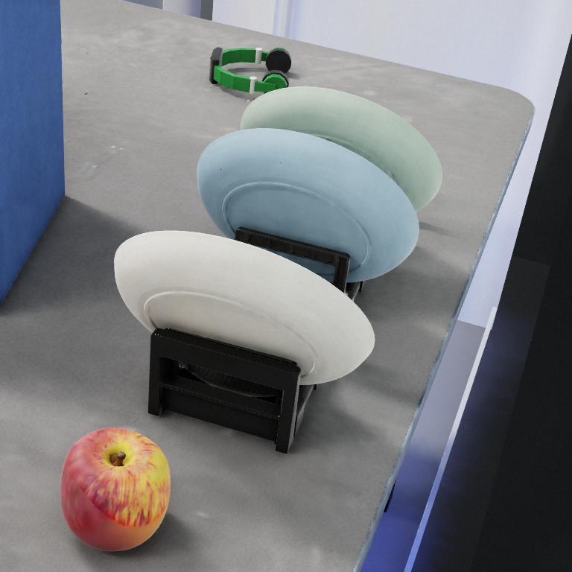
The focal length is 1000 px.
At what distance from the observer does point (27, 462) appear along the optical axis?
709 mm

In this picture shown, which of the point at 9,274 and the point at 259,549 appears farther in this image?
the point at 9,274

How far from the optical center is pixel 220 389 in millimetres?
744

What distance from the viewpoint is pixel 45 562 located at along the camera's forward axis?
2.095 feet

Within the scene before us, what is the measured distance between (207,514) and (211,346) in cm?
11.7

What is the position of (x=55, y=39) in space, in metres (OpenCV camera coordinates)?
(-0.210, -0.225, 0.911)

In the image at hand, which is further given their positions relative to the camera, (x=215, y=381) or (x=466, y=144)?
(x=466, y=144)

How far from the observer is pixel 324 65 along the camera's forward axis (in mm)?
1387

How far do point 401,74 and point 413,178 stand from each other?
0.535m

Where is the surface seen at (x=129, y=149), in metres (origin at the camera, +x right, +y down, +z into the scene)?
(-0.175, -0.153, 1.122)

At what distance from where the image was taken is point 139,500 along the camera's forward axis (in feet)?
2.037

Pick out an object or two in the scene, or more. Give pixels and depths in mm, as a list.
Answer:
- off-white plate (193, 268): 646 mm
- red apple (97, 478): 618 mm
- black plate rack (253, 378): 714 mm
- blue plate (264, 167): 780 mm
- headphones (272, 82): 1257 mm

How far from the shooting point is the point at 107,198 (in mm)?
1026

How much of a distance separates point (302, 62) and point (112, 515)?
0.902 meters

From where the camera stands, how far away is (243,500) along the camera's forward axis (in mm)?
700

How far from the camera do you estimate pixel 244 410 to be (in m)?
0.732

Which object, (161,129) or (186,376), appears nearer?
(186,376)

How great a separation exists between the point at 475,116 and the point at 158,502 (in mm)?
820
